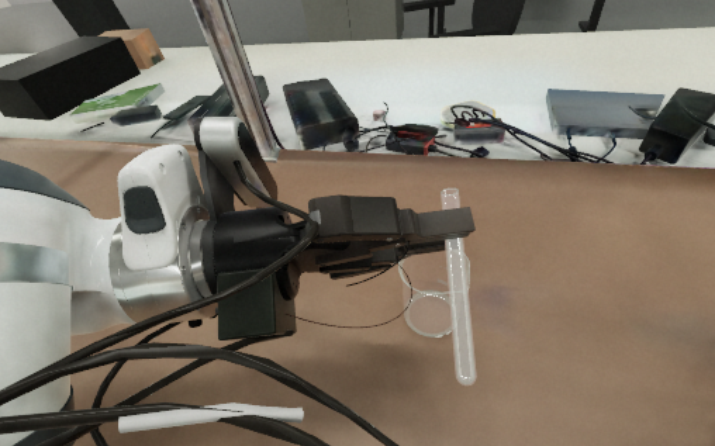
Need depth of the point at [16, 180] from the camera. (Unit: centimetres) 19 centimeters
Where along the depth axis is the clear test tube at [456, 314], counting from the camera? (Unit: centimetres) 25 centimeters
Which sits further from the lens, the point at [365, 200] or the point at [238, 405]? The point at [365, 200]
Depth of the point at [619, 435] from the viewer? (Unit: centimetres) 32 centimeters
Let me know the depth of the point at [615, 372]. (Unit: centimetres) 36 centimeters
Please tell me whether the point at [362, 127] or the point at [38, 103] is farther from the camera. The point at [38, 103]
The clear test tube at [456, 314] and the point at [619, 435]: distance? (Unit: centimetres) 23 centimeters
